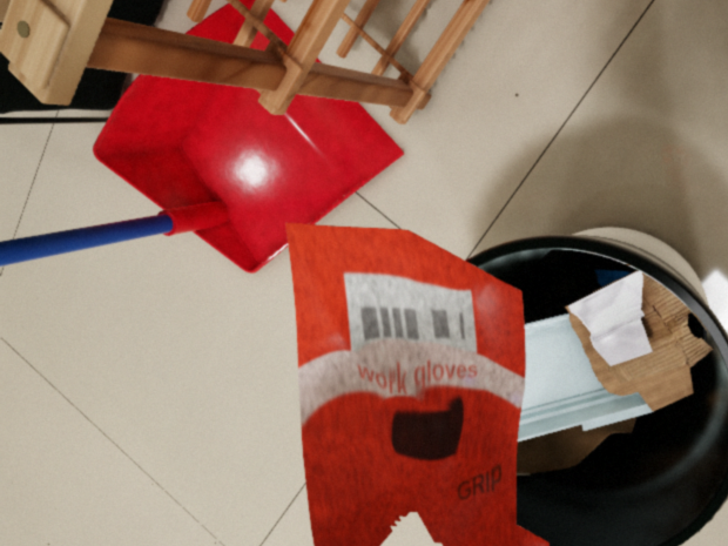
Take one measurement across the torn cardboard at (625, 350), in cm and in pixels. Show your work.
Real size ≈ 9.8 cm
Opposite edges: (591, 368), (687, 320)
Apparent size = √((687 - 591)² + (368 - 320)²) = 107 px
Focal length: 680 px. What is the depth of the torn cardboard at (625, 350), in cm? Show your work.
Depth = focal length · real size / apparent size = 680 · 9.8 / 107 = 62.3 cm
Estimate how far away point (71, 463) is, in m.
1.15
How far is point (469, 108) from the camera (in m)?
0.75
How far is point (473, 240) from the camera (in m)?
0.79
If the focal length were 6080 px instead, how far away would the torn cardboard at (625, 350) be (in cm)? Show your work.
Depth = focal length · real size / apparent size = 6080 · 9.8 / 107 = 556.9 cm
